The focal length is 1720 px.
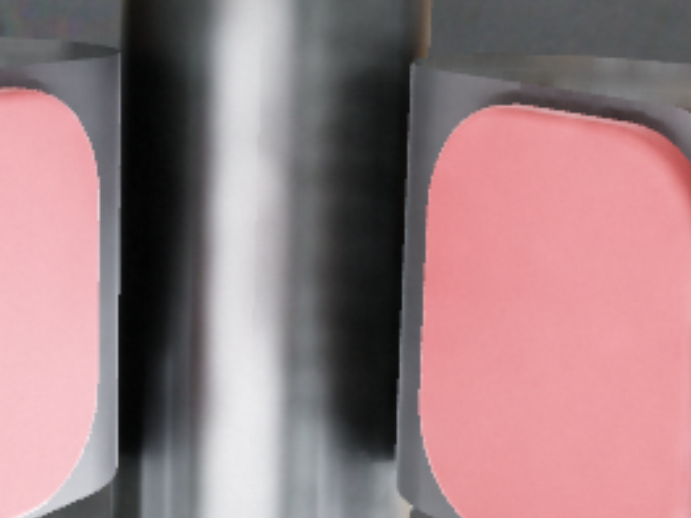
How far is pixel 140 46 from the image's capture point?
152 mm

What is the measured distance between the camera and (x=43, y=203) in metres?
0.13

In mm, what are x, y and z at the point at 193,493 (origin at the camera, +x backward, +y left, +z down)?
(-154, 14, 21)

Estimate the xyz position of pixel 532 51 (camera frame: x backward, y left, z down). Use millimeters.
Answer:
(-213, -23, -26)

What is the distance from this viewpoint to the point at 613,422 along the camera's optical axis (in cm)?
12.4

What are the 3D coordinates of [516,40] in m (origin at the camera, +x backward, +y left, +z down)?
(-0.213, -0.021, -0.027)

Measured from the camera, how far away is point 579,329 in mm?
126

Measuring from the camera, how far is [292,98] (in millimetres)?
148

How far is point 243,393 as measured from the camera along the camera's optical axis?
152 mm

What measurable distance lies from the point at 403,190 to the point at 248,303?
18 millimetres

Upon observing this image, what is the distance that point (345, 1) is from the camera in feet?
0.49

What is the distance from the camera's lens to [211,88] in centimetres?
14.8

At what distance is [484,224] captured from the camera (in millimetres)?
133
